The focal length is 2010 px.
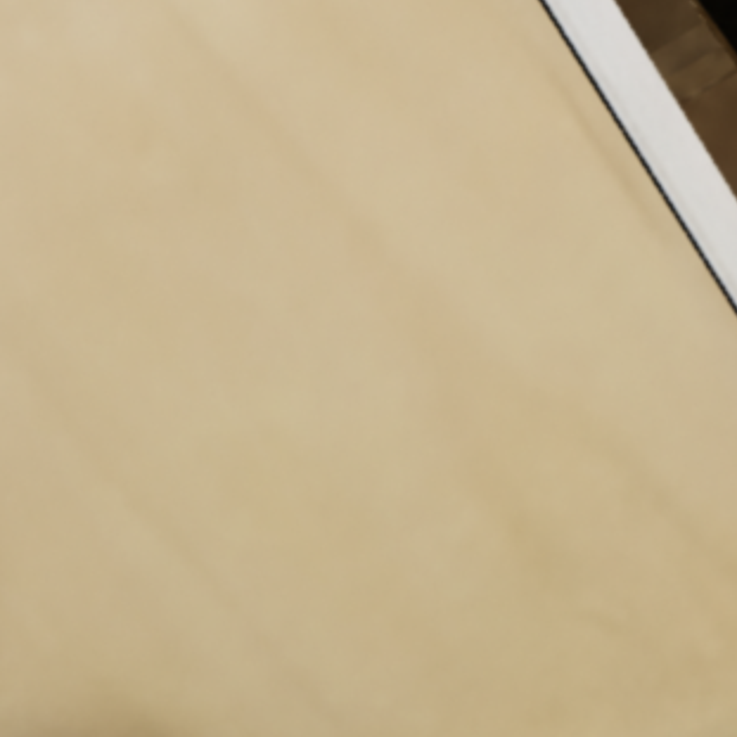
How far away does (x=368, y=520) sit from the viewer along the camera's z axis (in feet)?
1.043

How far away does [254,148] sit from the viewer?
0.290 metres

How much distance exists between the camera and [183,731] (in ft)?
1.095

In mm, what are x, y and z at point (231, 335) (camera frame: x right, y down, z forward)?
(-21, -5, 303)

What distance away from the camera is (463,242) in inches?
11.72

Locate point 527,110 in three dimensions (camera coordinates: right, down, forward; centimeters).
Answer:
(2.3, -3.7, 28.9)

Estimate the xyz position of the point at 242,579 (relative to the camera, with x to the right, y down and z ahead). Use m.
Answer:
(-0.020, 0.033, 0.322)

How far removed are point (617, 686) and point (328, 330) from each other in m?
0.079

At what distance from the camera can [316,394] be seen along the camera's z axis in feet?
1.010

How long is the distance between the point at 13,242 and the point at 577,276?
84 mm

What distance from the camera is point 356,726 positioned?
335mm

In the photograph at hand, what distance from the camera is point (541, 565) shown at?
323 mm

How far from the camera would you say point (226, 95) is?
0.286m

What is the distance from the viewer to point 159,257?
0.972ft
